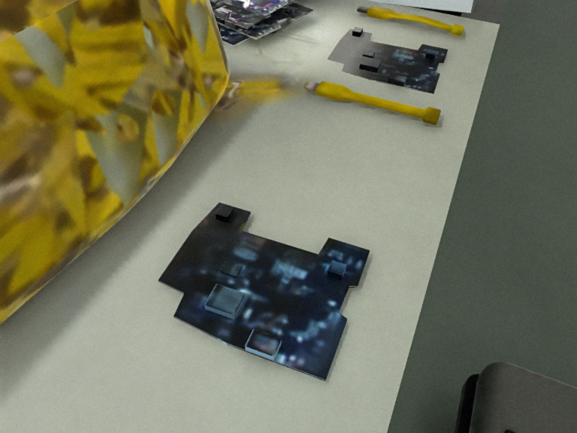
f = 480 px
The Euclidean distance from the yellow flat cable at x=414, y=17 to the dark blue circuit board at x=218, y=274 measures 0.22 m.
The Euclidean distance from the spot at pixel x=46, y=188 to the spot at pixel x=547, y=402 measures 0.85 m.
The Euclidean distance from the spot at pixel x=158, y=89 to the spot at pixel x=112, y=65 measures 0.02 m.
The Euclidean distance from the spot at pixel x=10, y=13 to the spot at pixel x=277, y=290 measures 0.11 m.
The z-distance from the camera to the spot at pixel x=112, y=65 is 0.16 m.
